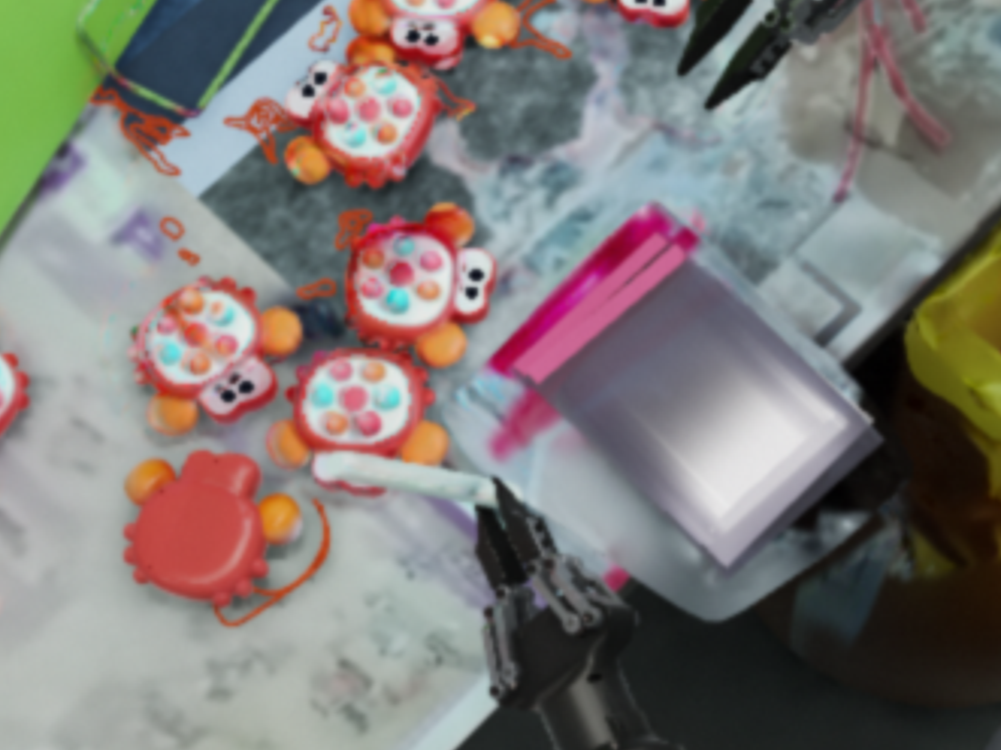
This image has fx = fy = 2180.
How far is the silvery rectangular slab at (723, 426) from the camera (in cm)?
145.3
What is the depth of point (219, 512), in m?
1.354
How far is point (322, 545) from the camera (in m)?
1.364
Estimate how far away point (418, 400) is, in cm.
138.0
